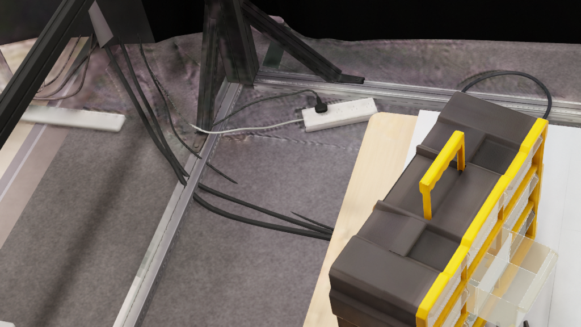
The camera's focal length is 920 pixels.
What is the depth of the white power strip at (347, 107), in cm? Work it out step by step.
True size ≈ 21.8 cm
Edges: (302, 116), (374, 102)
Size in pixels = √((374 - 302)² + (116 - 102)²) = 73 px
Depth = focal length × true size / size in pixels = 920 × 21.8 / 73 = 274.7 cm
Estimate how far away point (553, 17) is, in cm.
271.9
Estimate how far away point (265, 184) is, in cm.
261.8
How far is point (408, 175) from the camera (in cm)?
136.4
